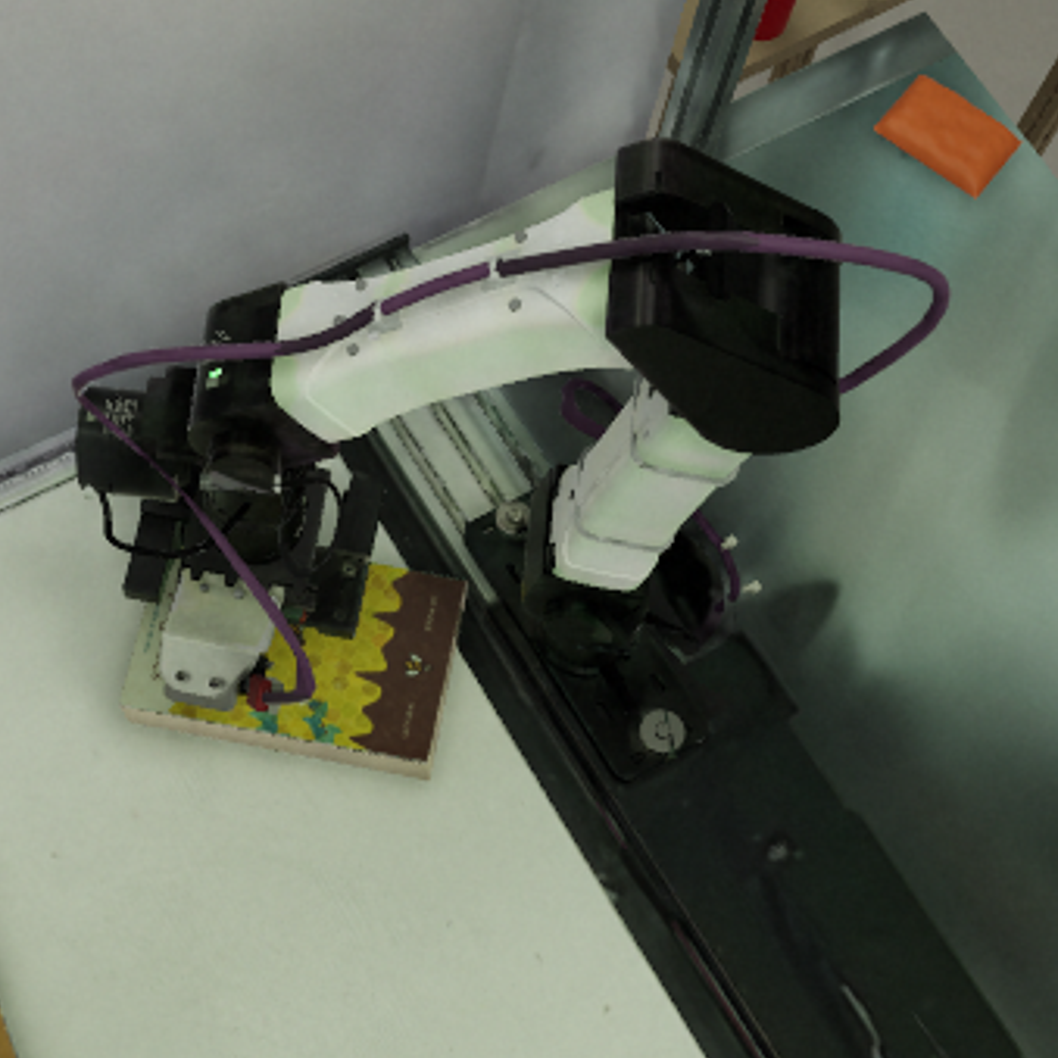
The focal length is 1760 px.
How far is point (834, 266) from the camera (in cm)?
77.0
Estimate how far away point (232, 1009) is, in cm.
104.0
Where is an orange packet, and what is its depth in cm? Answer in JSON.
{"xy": [944, 145], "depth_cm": 125.6}
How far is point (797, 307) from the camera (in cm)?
74.9
